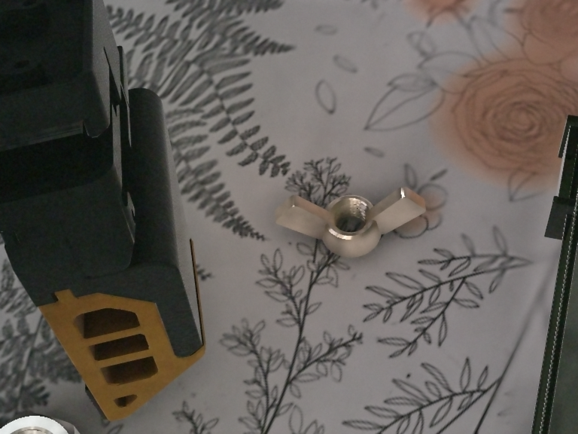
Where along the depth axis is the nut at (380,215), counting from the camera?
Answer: 254 mm
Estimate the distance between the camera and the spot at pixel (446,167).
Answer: 274 mm
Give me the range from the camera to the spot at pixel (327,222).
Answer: 256 mm
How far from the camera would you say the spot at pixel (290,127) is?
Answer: 286 mm
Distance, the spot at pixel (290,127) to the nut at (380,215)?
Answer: 47 mm
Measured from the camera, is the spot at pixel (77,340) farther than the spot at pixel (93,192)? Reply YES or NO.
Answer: YES
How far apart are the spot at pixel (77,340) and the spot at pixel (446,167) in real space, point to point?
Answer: 128 mm
